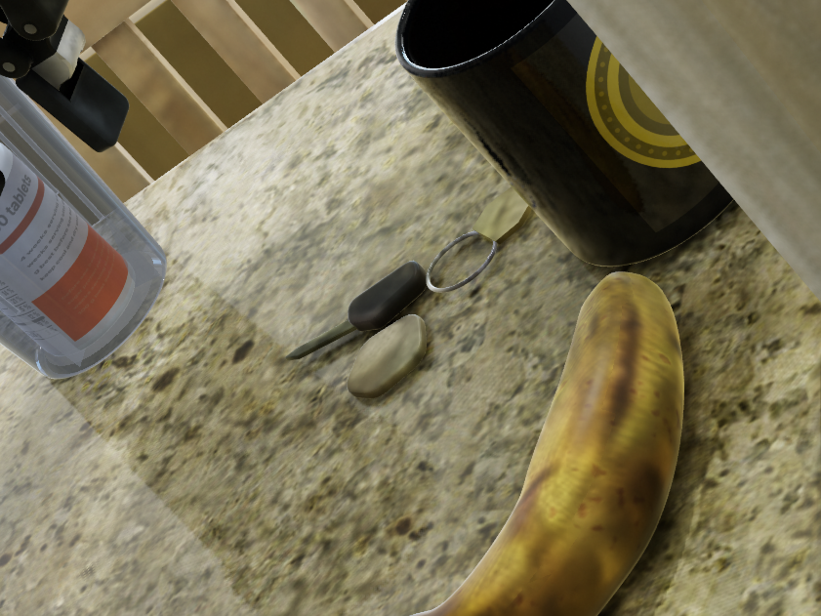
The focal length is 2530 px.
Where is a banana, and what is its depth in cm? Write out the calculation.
Pixel: (634, 387)
Edges: (534, 450), (659, 519)
Size in pixels = √((659 − 534)² + (519 − 450)²) = 143 px
Actual size ≈ 4.1 cm
Distance from the camera = focal length × actual size / size in pixels = 2530 × 4.1 / 143 = 72.5 cm
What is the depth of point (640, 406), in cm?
73.3
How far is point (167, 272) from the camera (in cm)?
103.7
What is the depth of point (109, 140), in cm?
79.2
